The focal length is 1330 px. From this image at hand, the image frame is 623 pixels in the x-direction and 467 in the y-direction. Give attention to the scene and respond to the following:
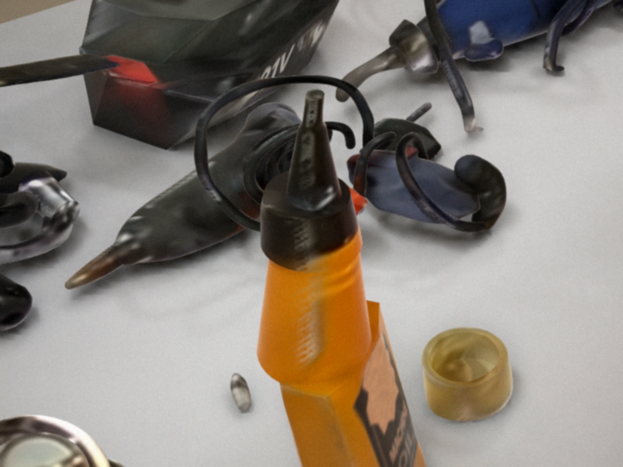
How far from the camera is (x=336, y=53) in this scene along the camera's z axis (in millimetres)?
680

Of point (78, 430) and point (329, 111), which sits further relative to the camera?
point (329, 111)

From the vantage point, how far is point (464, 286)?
52.5 cm

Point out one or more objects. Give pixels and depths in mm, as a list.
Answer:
- orange bottle (350, 349): 396 mm
- small yellowish cap (468, 386): 457 mm

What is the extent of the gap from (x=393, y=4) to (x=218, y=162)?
196 millimetres

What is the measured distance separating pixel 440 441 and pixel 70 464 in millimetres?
162

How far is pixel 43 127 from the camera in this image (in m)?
0.658

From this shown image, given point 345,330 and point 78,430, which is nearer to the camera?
point 78,430

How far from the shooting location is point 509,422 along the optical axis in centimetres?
46.5

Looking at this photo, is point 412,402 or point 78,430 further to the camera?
point 412,402

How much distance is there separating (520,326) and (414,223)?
78mm

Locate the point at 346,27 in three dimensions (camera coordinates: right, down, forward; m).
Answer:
(0.019, -0.108, 0.699)

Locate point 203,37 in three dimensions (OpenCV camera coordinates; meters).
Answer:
(-0.049, -0.089, 0.603)

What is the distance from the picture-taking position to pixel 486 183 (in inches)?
21.07

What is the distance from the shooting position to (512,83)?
63.7 cm

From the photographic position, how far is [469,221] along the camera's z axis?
0.537m

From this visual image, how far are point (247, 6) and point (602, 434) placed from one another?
261mm

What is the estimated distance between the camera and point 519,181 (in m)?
0.575
